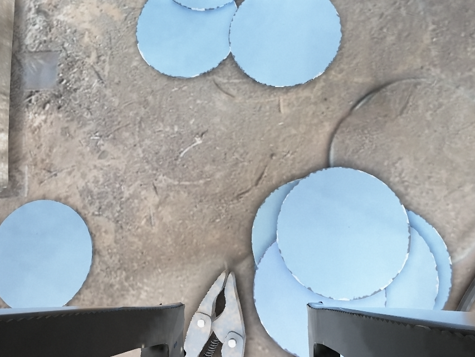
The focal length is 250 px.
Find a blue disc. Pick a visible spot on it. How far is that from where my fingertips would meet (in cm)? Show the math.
Where the fingertips would meet: pixel (246, 325), depth ≈ 7.9 cm
Blue disc: pixel (262, 52), depth ≈ 25.9 cm
Ahead = object depth - fingertip depth = 25.9 - 7.9 = 18.0 cm
Right of the fingertips ≈ -0.1 cm
Down from the fingertips ≈ -17.8 cm
Total distance = √(ahead² + right² + down²) = √(18.0² + (-0.1)² + (-17.8)²) = 25.3 cm
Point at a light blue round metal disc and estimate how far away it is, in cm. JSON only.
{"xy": [54, 259], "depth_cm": 25.8}
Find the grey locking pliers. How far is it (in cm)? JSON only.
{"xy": [234, 339], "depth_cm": 22.0}
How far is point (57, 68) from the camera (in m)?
0.285
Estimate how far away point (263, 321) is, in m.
0.224
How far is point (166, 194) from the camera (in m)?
0.256
